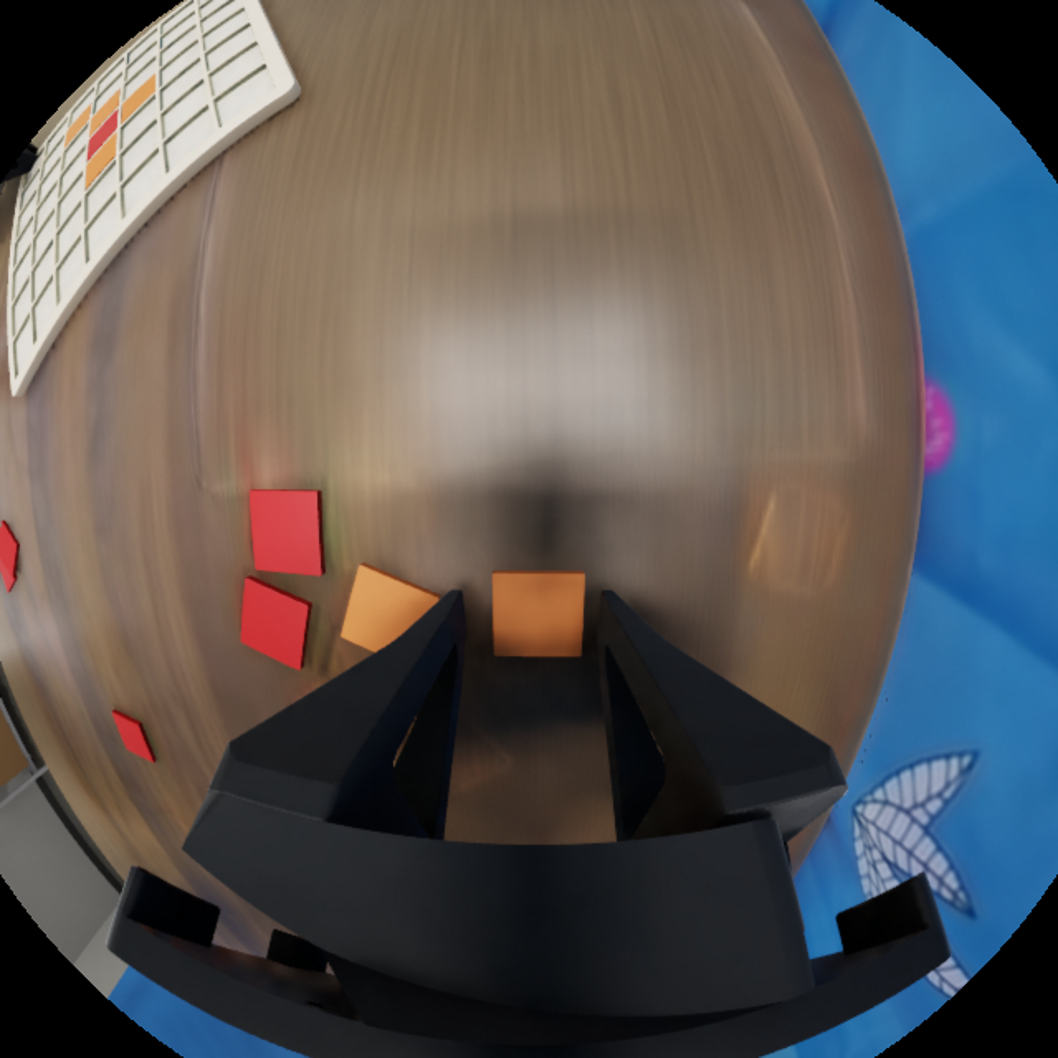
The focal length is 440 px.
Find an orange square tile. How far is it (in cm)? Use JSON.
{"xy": [521, 614], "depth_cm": 12.1}
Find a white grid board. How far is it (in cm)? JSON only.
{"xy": [245, 128], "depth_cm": 8.9}
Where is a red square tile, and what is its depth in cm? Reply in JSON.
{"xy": [286, 620], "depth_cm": 12.4}
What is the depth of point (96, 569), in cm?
12.8
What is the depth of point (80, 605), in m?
0.132
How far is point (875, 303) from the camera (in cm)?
10.3
